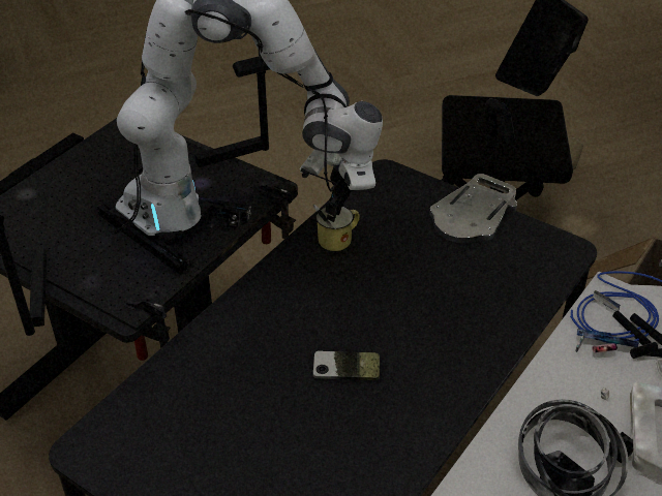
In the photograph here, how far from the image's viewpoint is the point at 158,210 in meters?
2.32

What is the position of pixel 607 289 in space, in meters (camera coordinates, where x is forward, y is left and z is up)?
(2.379, -0.694, -0.105)

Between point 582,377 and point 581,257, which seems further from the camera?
point 581,257

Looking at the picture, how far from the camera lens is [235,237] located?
2.41 metres

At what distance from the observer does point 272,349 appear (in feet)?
7.23

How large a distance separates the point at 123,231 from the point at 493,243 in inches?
37.69

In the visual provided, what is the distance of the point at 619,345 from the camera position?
223.8 centimetres

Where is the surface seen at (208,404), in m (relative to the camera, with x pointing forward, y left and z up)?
(2.082, 0.269, -0.344)

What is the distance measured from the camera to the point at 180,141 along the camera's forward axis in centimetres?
224.6

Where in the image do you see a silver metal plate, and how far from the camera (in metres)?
[453,214], 2.540 metres

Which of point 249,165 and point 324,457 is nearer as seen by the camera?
point 324,457

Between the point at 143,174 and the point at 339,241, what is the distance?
1.707 feet

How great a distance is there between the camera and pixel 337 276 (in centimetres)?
238.7

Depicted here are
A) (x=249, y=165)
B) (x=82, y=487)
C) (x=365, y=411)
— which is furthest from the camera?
(x=249, y=165)

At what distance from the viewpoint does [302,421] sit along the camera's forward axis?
2048 mm

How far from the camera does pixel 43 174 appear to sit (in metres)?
2.61

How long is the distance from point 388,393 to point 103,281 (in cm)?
74.0

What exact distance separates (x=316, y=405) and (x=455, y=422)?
12.01 inches
